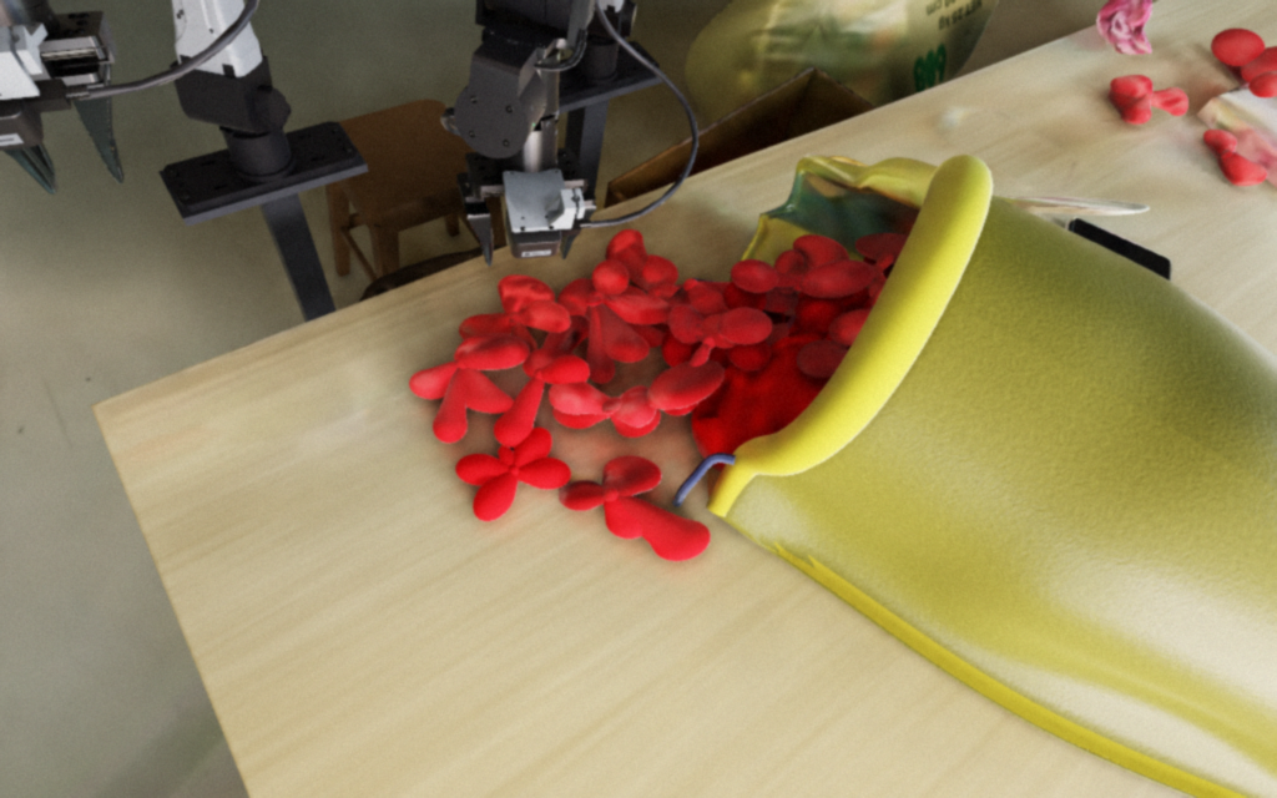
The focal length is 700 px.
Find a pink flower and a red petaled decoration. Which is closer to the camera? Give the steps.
Pink flower: pixel (1120, 18), depth ≈ 128.9 cm
Red petaled decoration: pixel (496, 353), depth ≈ 72.0 cm
Compare the depths: 72.0 < 128.9
Answer: red petaled decoration
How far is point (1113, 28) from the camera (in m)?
1.301
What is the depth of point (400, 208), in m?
1.271
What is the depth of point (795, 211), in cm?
91.3
